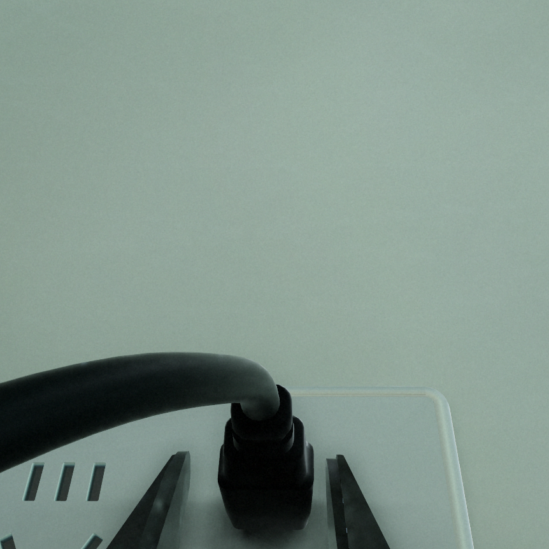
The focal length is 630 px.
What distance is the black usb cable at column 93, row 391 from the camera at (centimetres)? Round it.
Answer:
4 centimetres
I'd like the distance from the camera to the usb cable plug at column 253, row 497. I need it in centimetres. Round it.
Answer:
10 centimetres
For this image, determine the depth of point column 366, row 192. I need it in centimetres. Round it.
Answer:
19 centimetres
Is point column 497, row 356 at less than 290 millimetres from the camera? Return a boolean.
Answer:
true
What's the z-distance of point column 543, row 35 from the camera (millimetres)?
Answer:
242 millimetres
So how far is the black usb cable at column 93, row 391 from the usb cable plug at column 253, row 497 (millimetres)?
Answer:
66 millimetres
